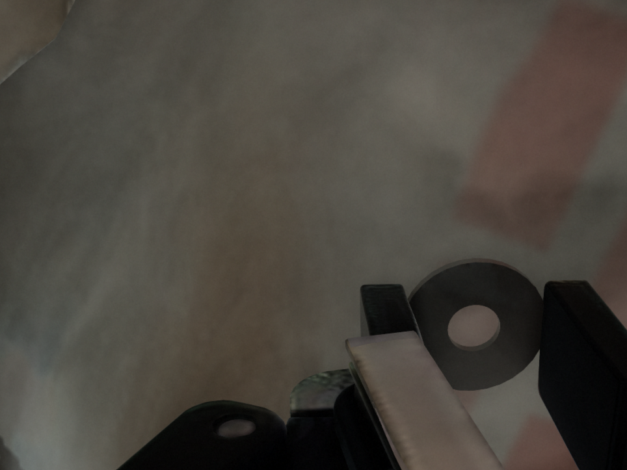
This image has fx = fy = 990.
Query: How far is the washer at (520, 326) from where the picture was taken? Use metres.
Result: It's about 0.169m away.
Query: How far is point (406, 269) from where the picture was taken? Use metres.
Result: It's about 0.206m away.
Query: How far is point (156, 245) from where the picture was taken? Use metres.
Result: It's about 0.189m away.
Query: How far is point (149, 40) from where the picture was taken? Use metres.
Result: It's about 0.179m away.
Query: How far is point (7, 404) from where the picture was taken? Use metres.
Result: It's about 0.205m away.
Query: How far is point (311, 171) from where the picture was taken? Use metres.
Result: It's about 0.193m away.
